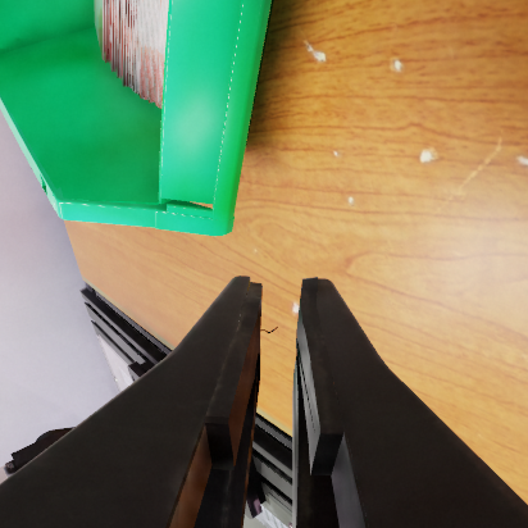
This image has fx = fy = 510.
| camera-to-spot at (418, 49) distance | 0.128 metres |
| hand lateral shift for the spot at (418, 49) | right 0.036 metres |
